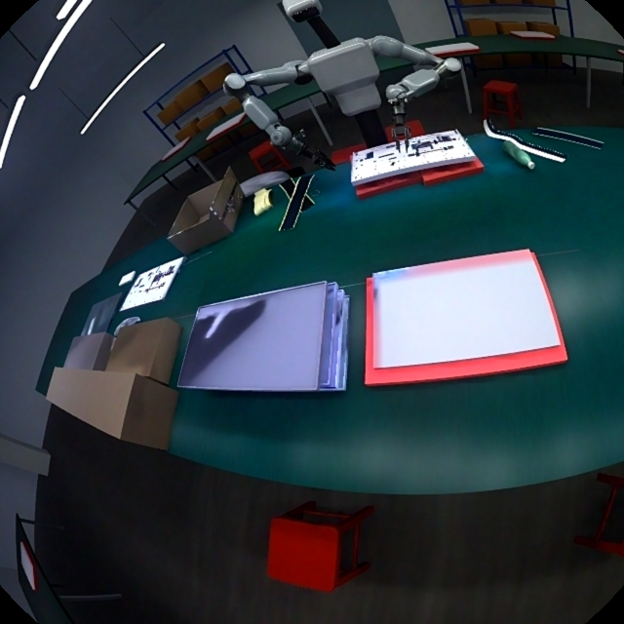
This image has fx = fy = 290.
the long cardboard box @ x=108, y=409 depth from viewpoint: 942 millimetres
the spot at pixel x=254, y=263 vs the white rectangular panel @ x=465, y=292 farther: the spot at pixel x=254, y=263
farther object (the spot at pixel x=544, y=240 | the spot at pixel x=276, y=137): the spot at pixel x=276, y=137
depth margin the spot at pixel x=405, y=153 over the spot at pixel x=281, y=553: 265 millimetres
